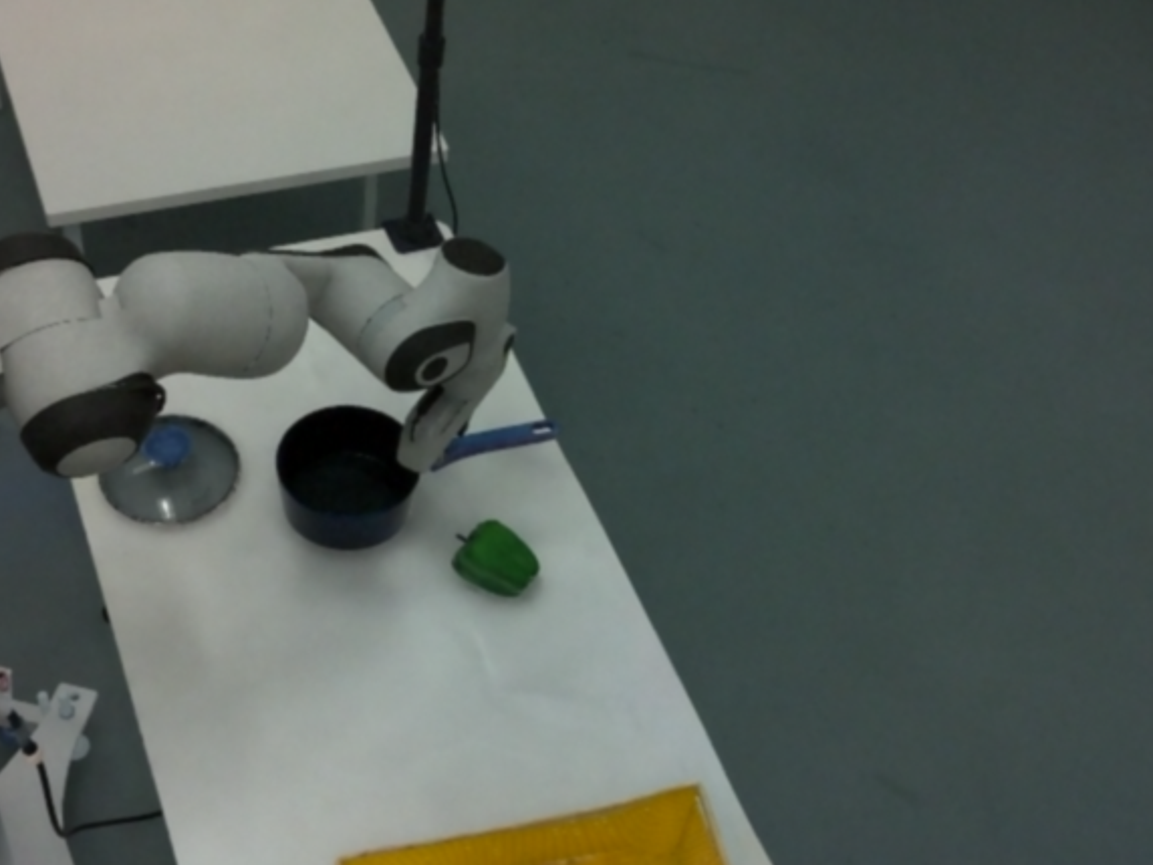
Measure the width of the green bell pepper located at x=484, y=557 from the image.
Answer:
Maybe 0.1 meters.
